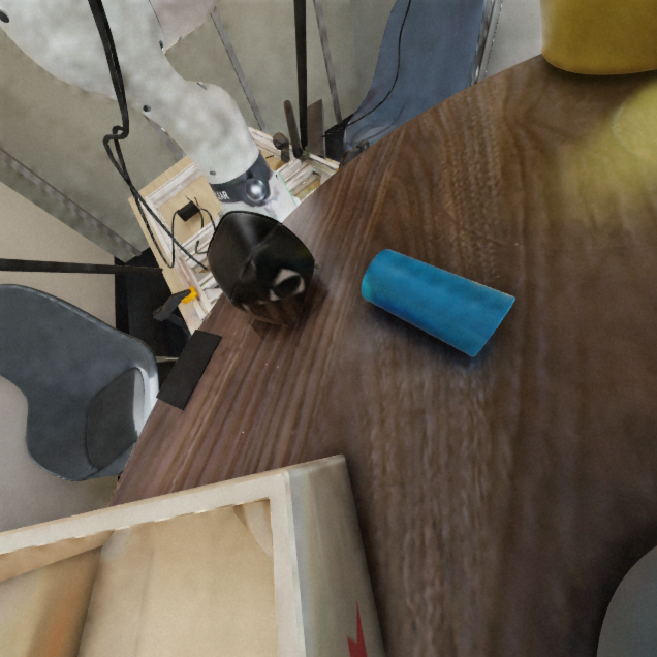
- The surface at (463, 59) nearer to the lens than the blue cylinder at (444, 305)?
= no
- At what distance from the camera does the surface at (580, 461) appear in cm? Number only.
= 8.3
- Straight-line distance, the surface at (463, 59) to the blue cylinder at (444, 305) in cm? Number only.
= 194.5
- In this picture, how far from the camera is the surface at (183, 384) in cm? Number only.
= 14.4
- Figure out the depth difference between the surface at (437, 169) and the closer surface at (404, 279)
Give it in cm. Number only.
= 6.8
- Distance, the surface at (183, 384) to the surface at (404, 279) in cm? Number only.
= 14.8
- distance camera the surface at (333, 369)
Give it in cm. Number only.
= 12.3
